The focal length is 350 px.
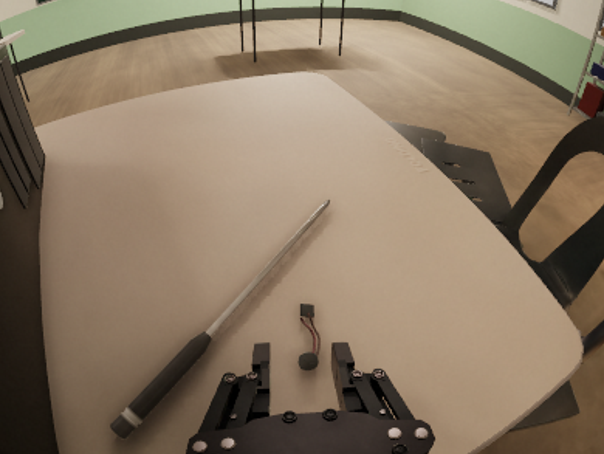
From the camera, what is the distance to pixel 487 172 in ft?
3.110

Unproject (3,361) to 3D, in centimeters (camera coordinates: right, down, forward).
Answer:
(-16.3, 7.4, 13.1)

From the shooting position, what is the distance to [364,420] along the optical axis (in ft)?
0.381

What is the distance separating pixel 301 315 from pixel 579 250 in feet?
2.417

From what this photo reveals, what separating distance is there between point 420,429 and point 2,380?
0.665ft

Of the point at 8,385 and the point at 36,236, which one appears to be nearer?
the point at 8,385

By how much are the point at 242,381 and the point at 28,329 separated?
0.538 ft

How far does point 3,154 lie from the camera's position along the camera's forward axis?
0.723 feet

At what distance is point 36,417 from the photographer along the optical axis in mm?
140

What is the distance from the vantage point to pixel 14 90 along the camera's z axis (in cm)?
27.4

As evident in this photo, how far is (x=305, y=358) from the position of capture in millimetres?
202

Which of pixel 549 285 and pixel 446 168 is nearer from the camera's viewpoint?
pixel 549 285

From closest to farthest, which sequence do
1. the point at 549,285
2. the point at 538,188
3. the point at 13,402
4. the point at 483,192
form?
1. the point at 13,402
2. the point at 549,285
3. the point at 538,188
4. the point at 483,192

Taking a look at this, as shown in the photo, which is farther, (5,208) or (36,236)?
(36,236)

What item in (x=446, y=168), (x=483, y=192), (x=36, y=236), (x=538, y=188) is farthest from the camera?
(x=446, y=168)

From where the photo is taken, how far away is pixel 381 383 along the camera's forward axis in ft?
0.464

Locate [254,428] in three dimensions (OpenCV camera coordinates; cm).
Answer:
(-1.6, 7.4, 11.3)

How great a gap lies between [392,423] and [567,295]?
0.769m

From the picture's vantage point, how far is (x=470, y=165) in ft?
3.179

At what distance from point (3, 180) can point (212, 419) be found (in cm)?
26.0

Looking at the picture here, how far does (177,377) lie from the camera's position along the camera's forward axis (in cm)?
18.9

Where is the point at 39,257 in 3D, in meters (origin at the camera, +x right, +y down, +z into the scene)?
(-0.238, 0.026, 0.253)

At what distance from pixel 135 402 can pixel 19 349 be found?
8.3 centimetres
